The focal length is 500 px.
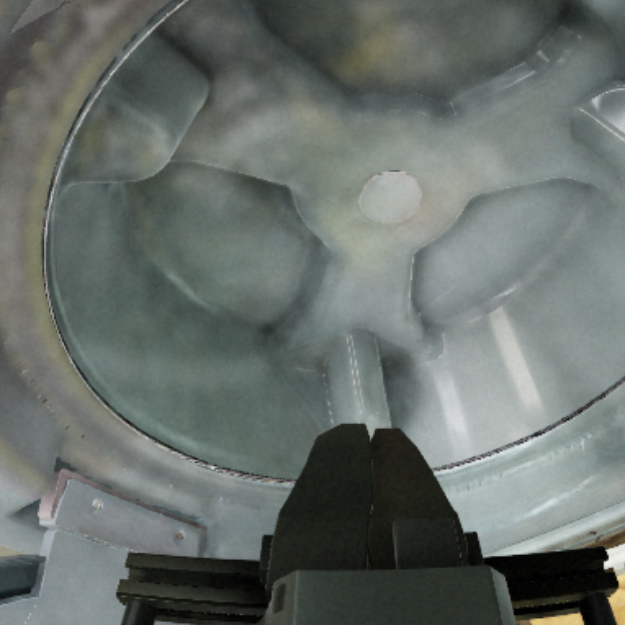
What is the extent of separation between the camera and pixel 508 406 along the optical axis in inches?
9.45

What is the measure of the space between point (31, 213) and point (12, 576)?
112 mm

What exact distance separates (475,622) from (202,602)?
0.178ft

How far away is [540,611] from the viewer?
0.078 m

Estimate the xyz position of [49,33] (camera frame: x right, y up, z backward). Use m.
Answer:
(-0.046, 0.050, -0.071)

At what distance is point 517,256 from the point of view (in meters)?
0.257

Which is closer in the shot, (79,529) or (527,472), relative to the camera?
(79,529)

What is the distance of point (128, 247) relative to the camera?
206mm

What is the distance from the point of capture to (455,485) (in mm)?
236

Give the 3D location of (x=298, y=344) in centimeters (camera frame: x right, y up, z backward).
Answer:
(-0.7, -1.7, -26.4)

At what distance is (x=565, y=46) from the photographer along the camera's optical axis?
0.525 ft

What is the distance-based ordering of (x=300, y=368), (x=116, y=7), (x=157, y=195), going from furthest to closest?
(x=300, y=368) → (x=157, y=195) → (x=116, y=7)

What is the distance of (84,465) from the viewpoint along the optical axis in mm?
162

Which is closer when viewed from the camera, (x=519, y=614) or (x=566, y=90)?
(x=519, y=614)

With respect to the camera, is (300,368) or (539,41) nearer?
(539,41)

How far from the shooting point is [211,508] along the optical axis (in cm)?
20.6

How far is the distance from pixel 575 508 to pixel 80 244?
9.86 inches

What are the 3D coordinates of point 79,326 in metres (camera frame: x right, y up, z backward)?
(-0.076, -0.003, -0.152)

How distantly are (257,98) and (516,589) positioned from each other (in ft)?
0.538

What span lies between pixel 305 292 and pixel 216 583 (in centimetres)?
18.2

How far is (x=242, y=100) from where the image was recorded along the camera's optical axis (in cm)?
16.6

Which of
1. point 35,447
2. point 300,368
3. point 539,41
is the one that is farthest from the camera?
point 300,368

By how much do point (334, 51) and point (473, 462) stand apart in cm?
19.3
